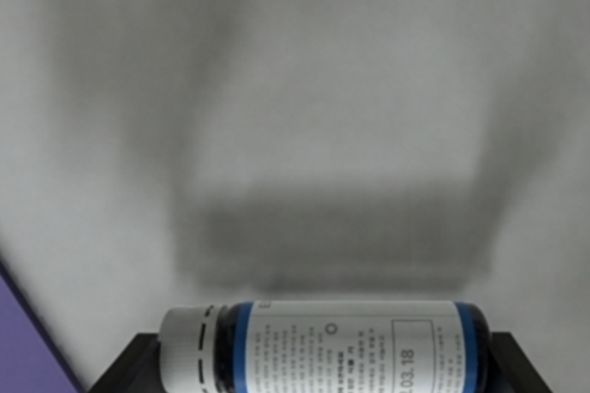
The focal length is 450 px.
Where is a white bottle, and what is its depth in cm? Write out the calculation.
Location: (342, 354)
Opposite edges: (215, 349), (486, 349)
Apparent size = 486 - 215 = 271 px
Physical size ≈ 6.2 cm
Depth = focal length · physical size / apparent size = 450 · 6.2 / 271 = 10.3 cm
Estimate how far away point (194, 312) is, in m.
0.110
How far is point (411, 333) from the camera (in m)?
0.103
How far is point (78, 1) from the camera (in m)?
0.109
